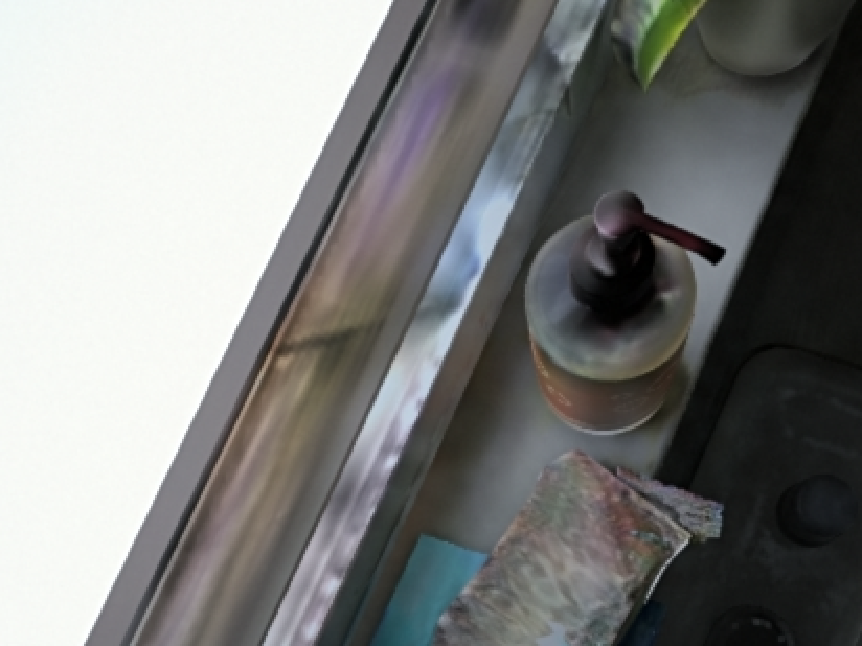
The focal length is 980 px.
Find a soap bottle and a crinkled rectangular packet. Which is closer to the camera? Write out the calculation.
Soap bottle: at (588, 391), depth ≈ 37.9 cm
Crinkled rectangular packet: at (607, 552), depth ≈ 42.7 cm
Comparison: 37.9 < 42.7
Closer: soap bottle
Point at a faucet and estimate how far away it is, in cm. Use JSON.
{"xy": [752, 640], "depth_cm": 65.9}
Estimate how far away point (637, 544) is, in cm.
42.7
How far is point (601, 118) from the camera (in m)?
0.492
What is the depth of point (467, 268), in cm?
42.8
